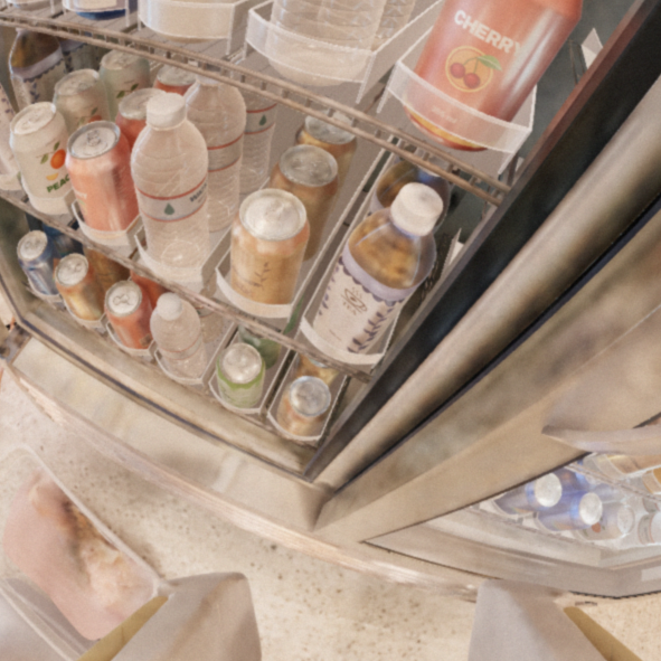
lens-to-water bottle at <330, 2> distance (inches) = 6.6
lens-to-point at <130, 659> distance (inches) = 1.5
lens-to-point at <81, 176> distance (inches) = 12.6
lens-to-point at <499, 586> distance (inches) = 2.4
lens-to-point at <260, 228> distance (inches) = 12.5
